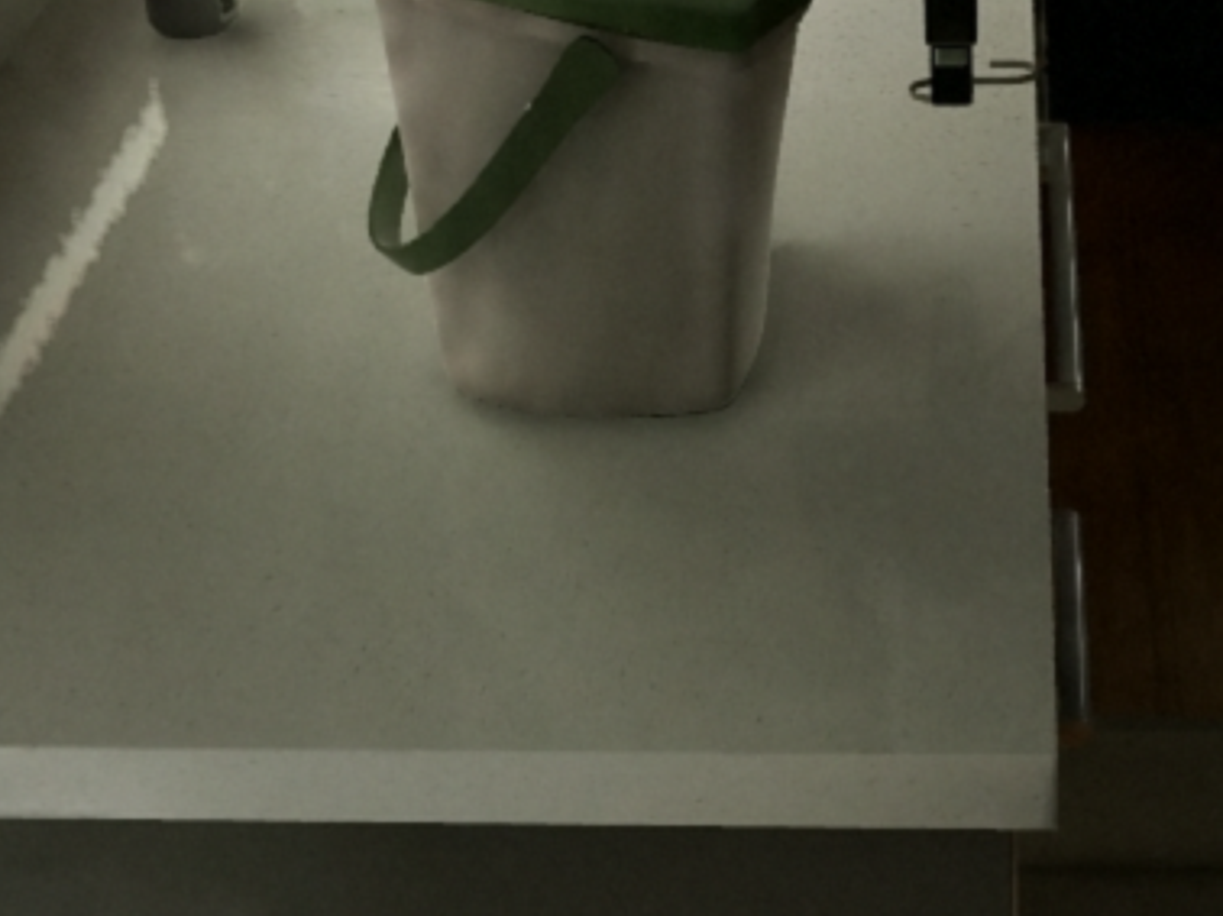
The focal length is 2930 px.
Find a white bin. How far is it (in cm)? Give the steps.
Location: (564, 50)
Edges: (391, 85), (782, 134)
Size in the image = sqrt((782 - 391)^2 + (134 - 85)^2) = 394 px
True size: about 17.7 cm
Depth = focal length * true size / size in the image = 2930 * 17.7 / 394 = 131.6 cm
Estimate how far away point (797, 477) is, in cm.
131.6
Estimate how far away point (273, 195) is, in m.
1.60
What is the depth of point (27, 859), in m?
1.22
